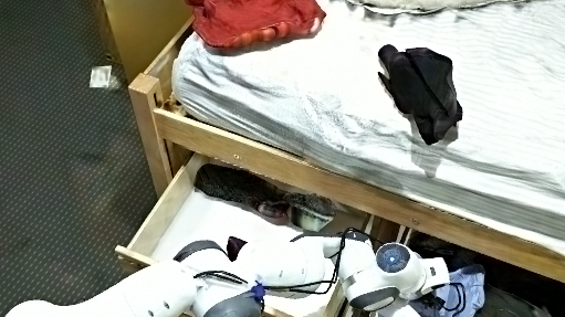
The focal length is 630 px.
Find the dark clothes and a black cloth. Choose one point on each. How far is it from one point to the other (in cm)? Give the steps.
Dark clothes: pixel (212, 183), depth: about 197.8 cm
Black cloth: pixel (418, 95), depth: about 133.0 cm
Gap in the image plane: about 51.3 cm
Depth gap = 197.8 - 133.0 = 64.8 cm
Total distance = sqrt(gap in the image plane^2 + depth gap^2) = sqrt(51.3^2 + 64.8^2) = 82.6 cm
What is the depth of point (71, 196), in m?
2.767
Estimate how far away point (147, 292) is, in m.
1.059
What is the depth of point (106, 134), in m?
2.976
